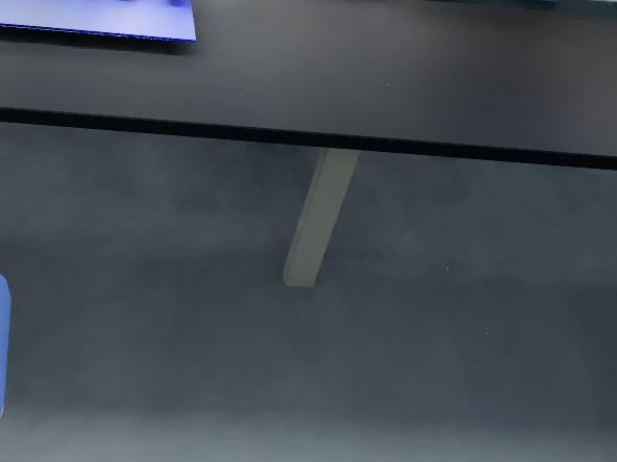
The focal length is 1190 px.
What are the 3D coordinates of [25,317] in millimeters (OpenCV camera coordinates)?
(-541, 169, 2258)

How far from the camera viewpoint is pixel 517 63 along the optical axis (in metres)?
1.92

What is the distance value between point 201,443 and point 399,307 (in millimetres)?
556

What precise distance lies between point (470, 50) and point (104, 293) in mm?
889

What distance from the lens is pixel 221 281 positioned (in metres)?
2.44

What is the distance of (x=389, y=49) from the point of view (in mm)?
1869

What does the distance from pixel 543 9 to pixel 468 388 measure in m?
0.77

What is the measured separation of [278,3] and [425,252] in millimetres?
899

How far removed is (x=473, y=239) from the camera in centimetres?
269.5

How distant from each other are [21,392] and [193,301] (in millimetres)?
408

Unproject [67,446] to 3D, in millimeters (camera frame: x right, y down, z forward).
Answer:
(-423, 380, 2092)

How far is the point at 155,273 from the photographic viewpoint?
2.41 m

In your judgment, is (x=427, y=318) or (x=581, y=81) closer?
(x=581, y=81)

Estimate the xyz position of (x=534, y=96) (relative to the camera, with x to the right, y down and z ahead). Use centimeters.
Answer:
(34.5, -20.8, 186.6)

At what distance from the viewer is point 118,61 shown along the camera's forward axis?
67.01 inches

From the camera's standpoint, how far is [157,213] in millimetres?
2527

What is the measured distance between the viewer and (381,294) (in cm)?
251.7

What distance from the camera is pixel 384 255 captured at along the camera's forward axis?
2.60m

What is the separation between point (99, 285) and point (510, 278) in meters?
0.89
